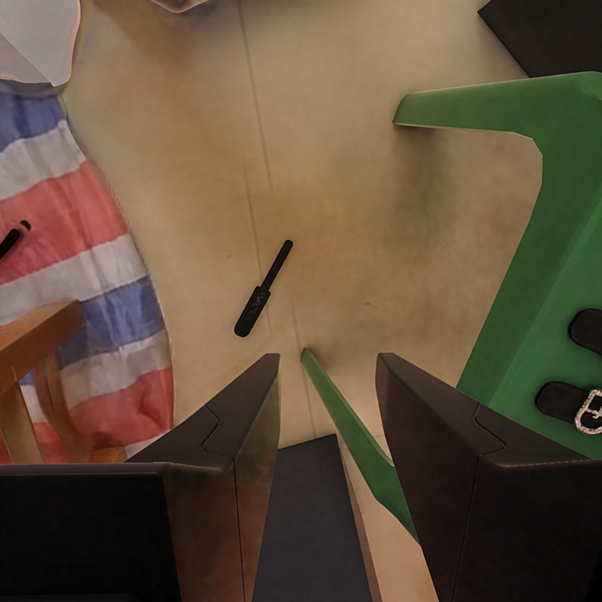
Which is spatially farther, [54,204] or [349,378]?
[349,378]

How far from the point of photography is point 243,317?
0.474m

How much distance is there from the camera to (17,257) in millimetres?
436

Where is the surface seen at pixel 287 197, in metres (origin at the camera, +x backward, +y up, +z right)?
(-0.441, 0.111, -0.015)

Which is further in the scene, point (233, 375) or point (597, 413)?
point (233, 375)

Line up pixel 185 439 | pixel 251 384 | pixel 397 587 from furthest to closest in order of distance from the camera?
1. pixel 397 587
2. pixel 251 384
3. pixel 185 439

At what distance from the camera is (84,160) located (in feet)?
1.346

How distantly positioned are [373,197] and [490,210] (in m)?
0.132

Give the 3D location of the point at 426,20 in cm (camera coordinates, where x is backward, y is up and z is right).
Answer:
(-40.0, 27.3, 12.2)

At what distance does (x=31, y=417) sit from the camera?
1.558 ft

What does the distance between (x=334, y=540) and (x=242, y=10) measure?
0.503 metres

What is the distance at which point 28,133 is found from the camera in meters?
0.403

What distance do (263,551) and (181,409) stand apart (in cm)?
19.3

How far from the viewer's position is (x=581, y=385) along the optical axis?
20.3 cm

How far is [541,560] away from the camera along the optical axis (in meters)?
0.047

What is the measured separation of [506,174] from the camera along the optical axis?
44.5cm

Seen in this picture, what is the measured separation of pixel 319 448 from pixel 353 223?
0.901 ft
